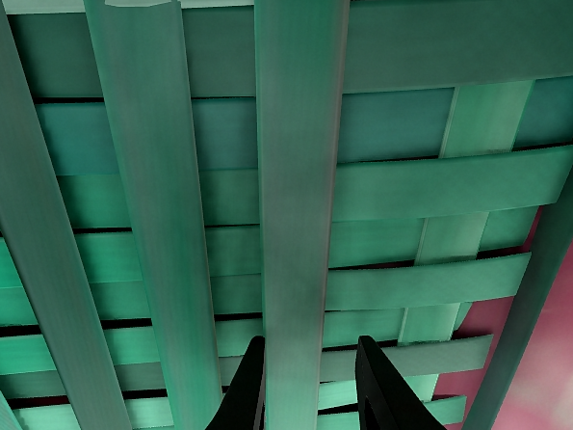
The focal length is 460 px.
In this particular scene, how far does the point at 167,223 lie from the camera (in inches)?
3.86

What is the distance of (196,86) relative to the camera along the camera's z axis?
0.271 ft

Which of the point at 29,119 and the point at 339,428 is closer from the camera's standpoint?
the point at 29,119

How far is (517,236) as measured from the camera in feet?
0.39

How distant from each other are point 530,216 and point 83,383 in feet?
0.42

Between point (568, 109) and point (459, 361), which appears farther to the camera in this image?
point (459, 361)

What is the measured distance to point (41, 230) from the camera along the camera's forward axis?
0.10 meters

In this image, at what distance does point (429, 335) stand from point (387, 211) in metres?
0.05

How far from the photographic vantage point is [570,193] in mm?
107

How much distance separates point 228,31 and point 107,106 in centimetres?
2.6

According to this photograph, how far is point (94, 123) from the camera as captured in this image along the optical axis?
8.7 cm

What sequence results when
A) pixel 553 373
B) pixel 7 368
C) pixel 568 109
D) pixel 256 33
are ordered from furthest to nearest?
pixel 553 373 > pixel 7 368 > pixel 568 109 > pixel 256 33

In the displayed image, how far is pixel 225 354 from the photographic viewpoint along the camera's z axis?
13.2cm

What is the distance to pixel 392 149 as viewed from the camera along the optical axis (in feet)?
0.31

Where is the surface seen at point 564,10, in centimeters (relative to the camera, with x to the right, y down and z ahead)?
(4.8, -3.5, 8.0)

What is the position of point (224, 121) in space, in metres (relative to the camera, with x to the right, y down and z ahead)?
(-0.012, -0.018, 0.088)

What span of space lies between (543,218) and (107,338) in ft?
0.39
